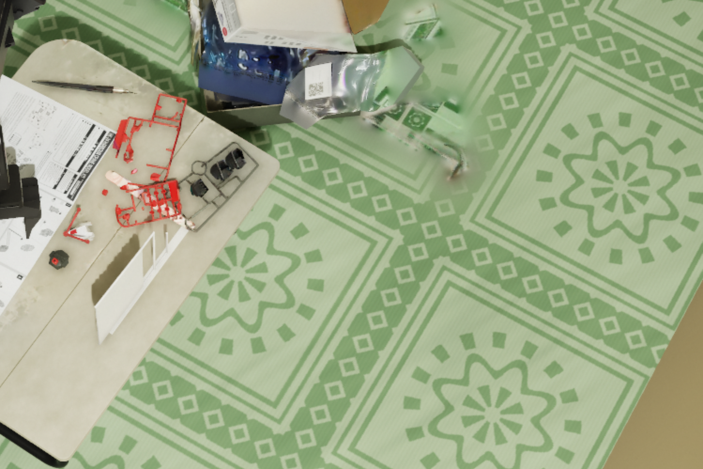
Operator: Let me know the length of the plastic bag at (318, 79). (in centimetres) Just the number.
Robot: 21
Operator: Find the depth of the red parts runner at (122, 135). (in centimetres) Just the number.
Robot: 243
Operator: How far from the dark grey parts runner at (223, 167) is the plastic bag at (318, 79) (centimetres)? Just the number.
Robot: 32
